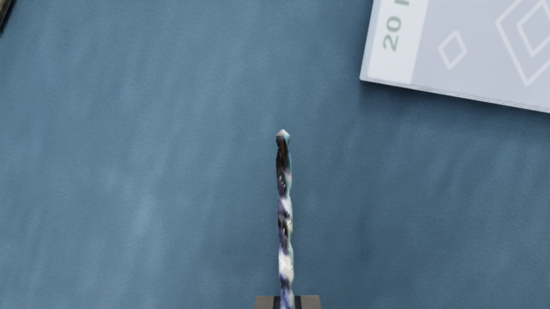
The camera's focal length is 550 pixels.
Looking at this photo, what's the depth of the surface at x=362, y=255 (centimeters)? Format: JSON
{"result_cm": 21.3}
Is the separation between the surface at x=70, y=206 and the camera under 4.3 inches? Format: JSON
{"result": false}
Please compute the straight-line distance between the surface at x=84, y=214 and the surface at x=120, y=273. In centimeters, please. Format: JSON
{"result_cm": 2.7}
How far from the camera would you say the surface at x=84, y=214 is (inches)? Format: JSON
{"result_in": 8.4}
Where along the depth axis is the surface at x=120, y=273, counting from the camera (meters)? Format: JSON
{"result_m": 0.216}
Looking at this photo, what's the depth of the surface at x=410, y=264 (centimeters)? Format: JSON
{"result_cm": 21.3}
